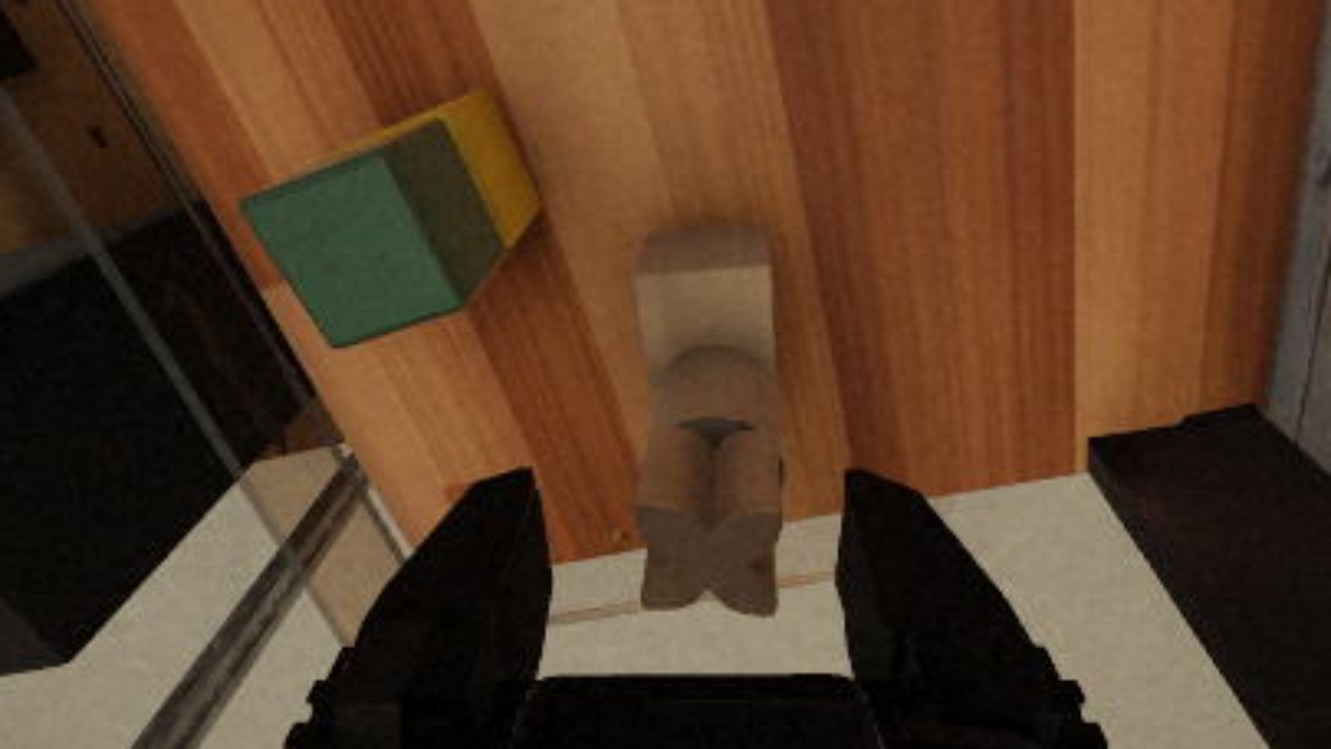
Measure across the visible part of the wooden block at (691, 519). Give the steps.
Real size: about 2.4 cm
Edge pixels: (634, 517), (781, 523)
Size in pixels = sqrt((781 - 634)^2 + (523 - 517)^2) = 147 px
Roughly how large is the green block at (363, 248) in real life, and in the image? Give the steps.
Real size: about 3.8 cm
Edge pixels: (289, 284), (479, 193)
Size in pixels = sqrt((479 - 289)^2 + (284 - 193)^2) = 211 px
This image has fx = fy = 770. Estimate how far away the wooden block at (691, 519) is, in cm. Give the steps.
Depth = focal length * real size / size in pixels = 770 * 2.4 / 147 = 12.6 cm
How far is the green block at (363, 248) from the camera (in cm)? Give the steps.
Depth = focal length * real size / size in pixels = 770 * 3.8 / 211 = 13.9 cm
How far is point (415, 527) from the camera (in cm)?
23.9
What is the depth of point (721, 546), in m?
0.13
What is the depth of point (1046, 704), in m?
0.09
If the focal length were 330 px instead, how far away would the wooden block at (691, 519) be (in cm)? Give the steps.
Depth = focal length * real size / size in pixels = 330 * 2.4 / 147 = 5.4 cm
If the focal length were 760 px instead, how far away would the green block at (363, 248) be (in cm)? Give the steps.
Depth = focal length * real size / size in pixels = 760 * 3.8 / 211 = 13.7 cm
